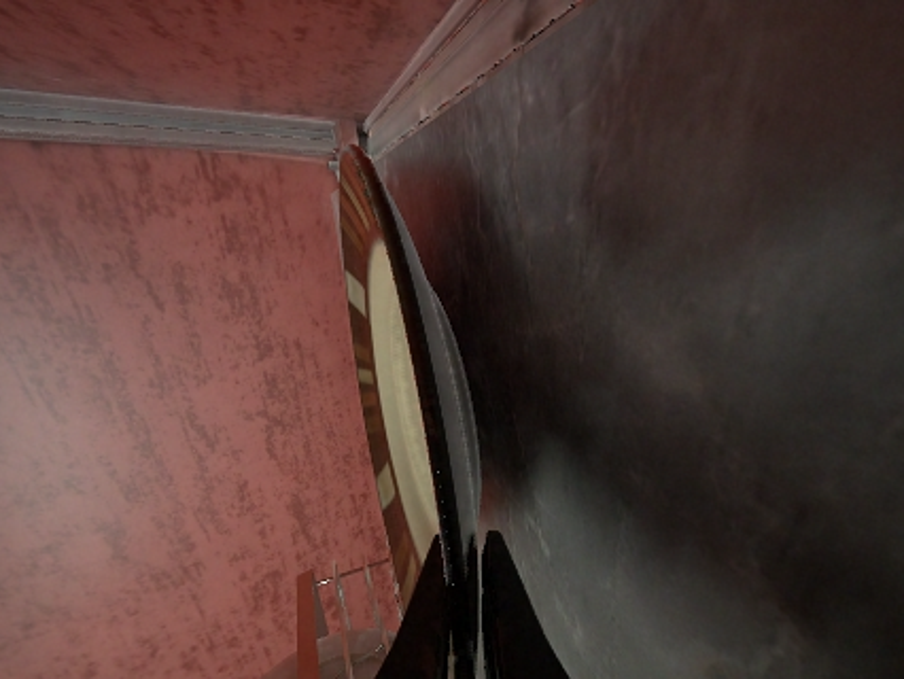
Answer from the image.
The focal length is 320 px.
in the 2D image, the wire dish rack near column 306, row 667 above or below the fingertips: below
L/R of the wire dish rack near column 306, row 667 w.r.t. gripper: left
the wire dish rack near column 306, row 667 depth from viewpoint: 23 centimeters
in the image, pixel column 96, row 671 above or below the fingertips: below
